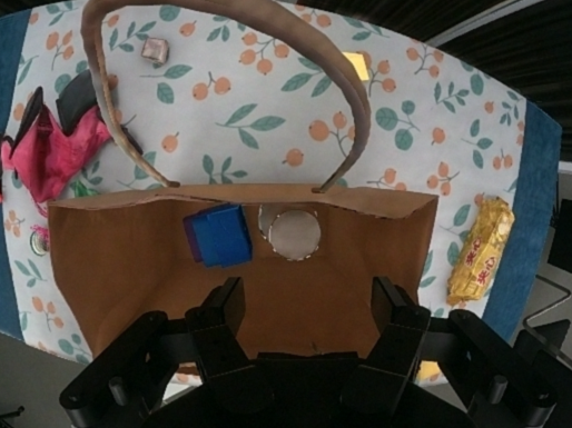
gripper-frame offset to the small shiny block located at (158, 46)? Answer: To bring the fingertips to the small shiny block located at (158, 46), the gripper must move 19 cm left, 23 cm up and 20 cm forward.
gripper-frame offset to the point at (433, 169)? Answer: To bring the fingertips to the point at (433, 169), the gripper must move 19 cm right, 6 cm up and 28 cm forward.
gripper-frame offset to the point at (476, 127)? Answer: To bring the fingertips to the point at (476, 127), the gripper must move 27 cm right, 14 cm up and 29 cm forward.
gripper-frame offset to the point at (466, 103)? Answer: To bring the fingertips to the point at (466, 103), the gripper must move 25 cm right, 18 cm up and 29 cm forward.
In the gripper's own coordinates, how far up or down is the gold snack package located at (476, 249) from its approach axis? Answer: The gripper's vertical error to the gold snack package located at (476, 249), expressed in its own frame, is 5 cm down.
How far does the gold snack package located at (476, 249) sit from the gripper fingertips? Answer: Straight-line range from the fingertips to the gold snack package located at (476, 249): 37 cm.
